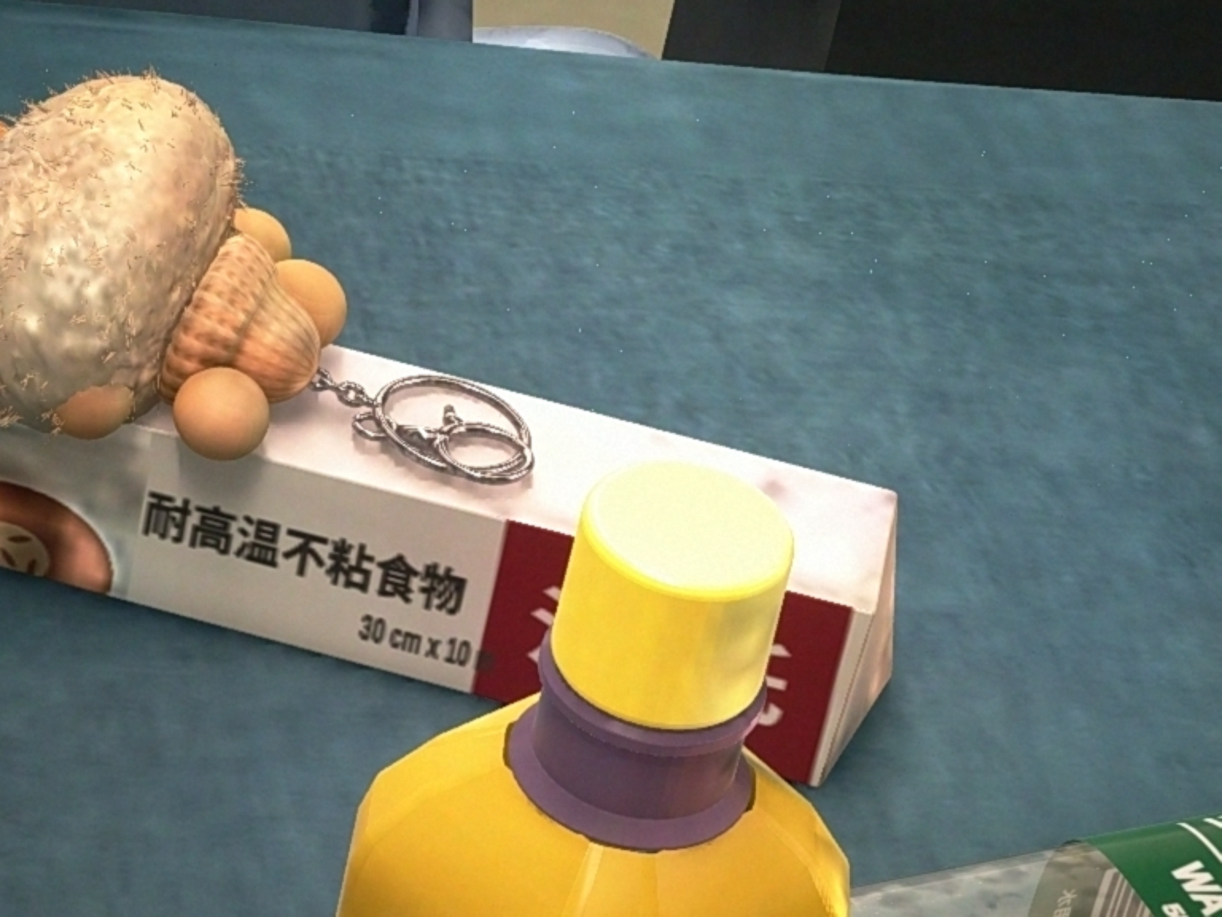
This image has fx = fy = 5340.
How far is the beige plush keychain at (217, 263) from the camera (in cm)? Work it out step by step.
Physical span ≈ 6.0 cm
Opposite edges: (200, 455), (229, 140)
Span in pixels = √((229 − 200)² + (455 − 140)²) = 316 px
Depth = focal length × physical span / span in pixels = 5340 × 6.0 / 316 = 101.4 cm
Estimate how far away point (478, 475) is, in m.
0.990
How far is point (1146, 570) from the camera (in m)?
1.080
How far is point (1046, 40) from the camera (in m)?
1.312
